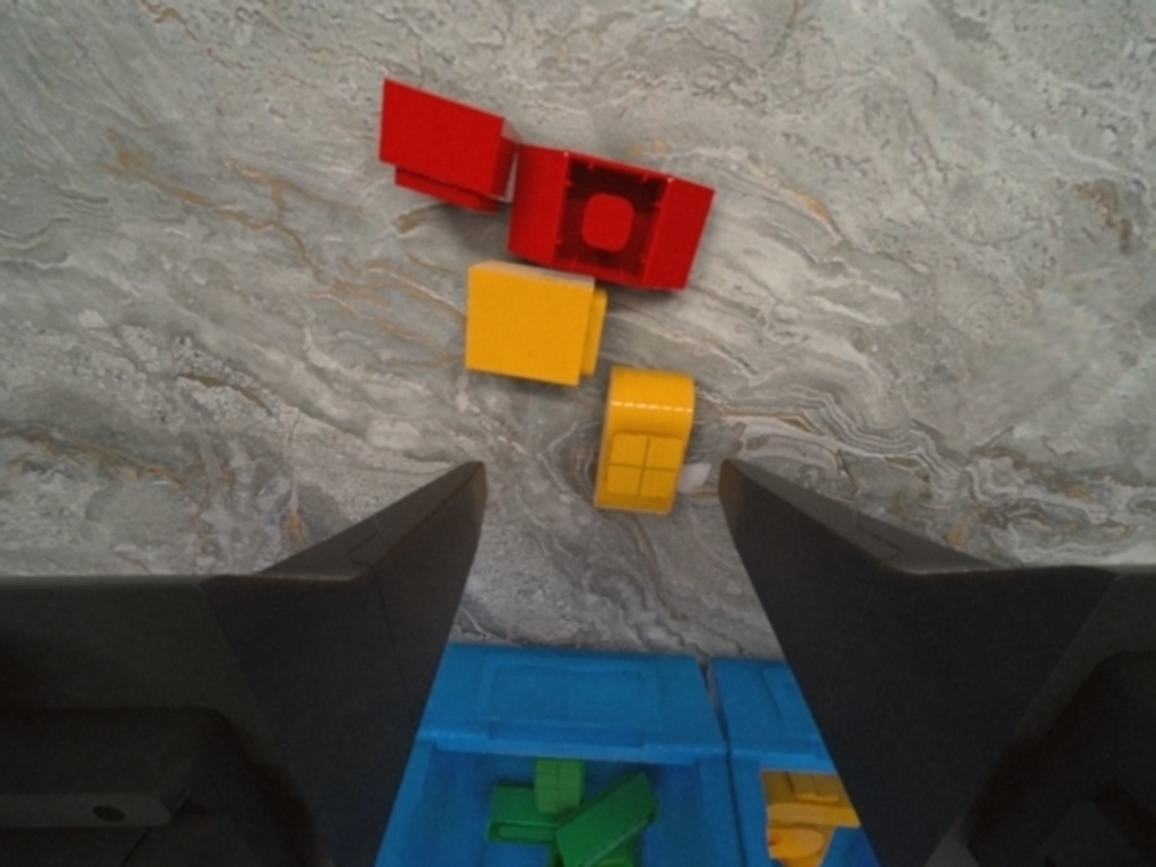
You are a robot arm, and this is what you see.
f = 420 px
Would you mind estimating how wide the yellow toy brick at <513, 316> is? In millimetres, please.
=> 43 mm
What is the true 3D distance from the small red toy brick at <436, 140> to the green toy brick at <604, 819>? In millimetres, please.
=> 352 mm
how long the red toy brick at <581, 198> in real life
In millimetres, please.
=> 63 mm
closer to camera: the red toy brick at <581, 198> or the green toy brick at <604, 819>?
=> the red toy brick
